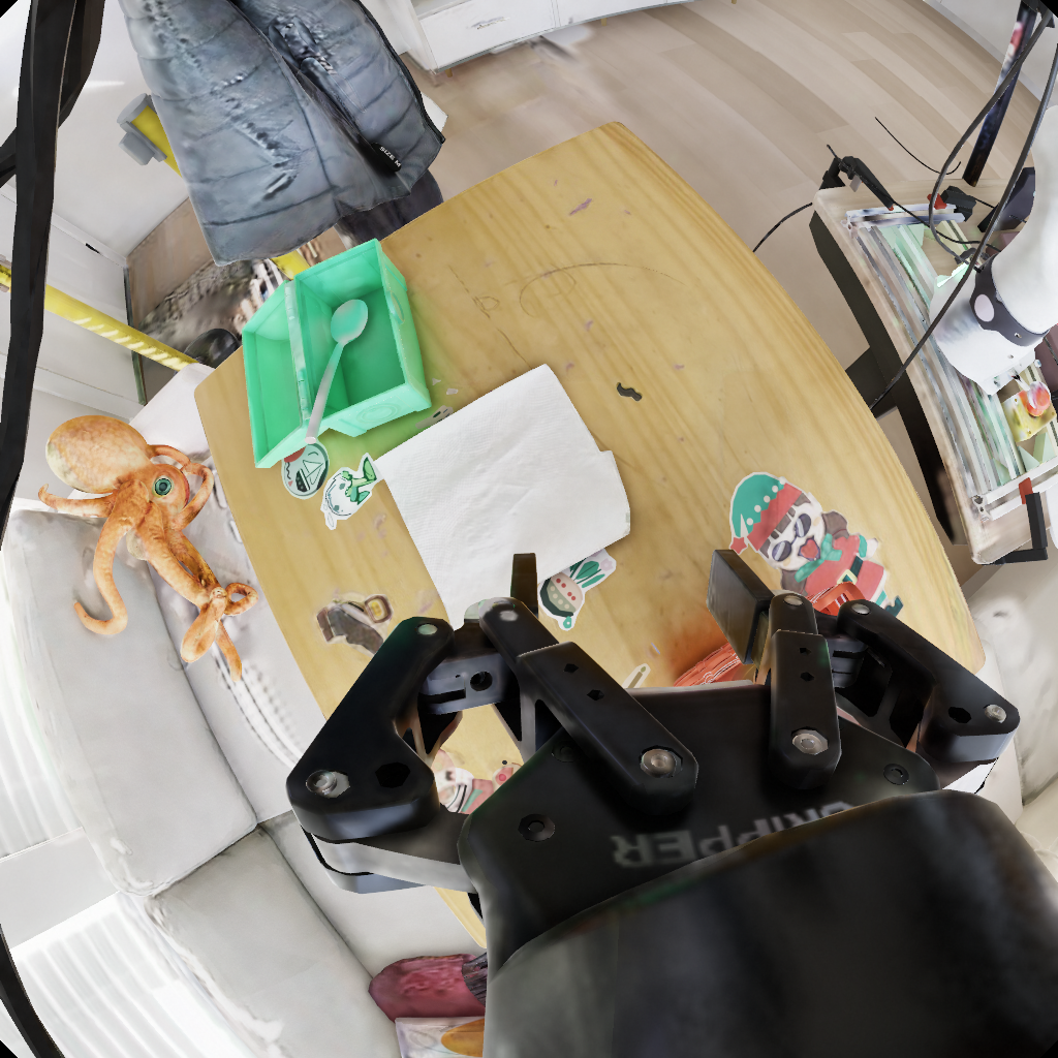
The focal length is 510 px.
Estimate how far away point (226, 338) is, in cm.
149.0
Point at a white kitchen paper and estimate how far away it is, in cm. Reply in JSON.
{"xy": [484, 485], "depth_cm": 36.8}
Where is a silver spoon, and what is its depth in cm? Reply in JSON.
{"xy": [342, 320], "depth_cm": 39.2}
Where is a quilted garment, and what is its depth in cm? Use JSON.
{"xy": [325, 130], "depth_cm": 44.9}
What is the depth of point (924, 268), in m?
0.539
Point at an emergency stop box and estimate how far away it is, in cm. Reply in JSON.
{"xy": [1029, 417], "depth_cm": 45.9}
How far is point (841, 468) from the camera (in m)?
0.331
